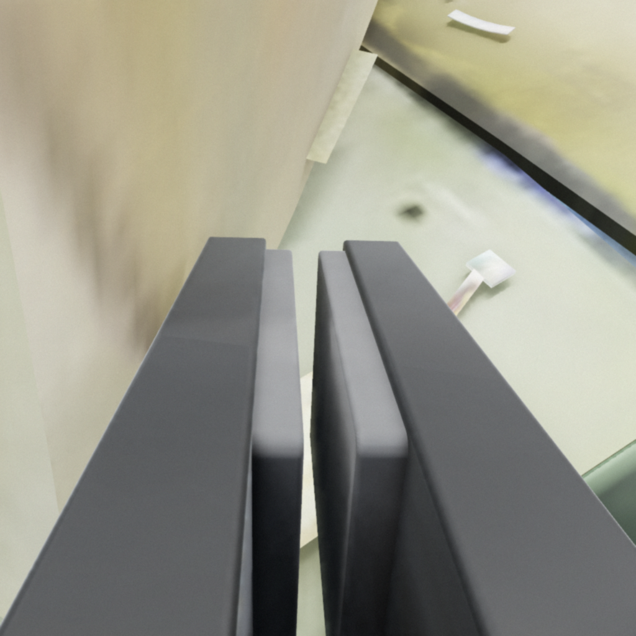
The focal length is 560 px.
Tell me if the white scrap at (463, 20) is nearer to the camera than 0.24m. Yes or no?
yes
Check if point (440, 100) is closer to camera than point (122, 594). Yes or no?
no
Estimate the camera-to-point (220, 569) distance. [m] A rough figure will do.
~0.02m
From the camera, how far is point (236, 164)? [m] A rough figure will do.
~0.07m
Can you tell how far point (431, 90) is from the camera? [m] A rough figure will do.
~0.14m
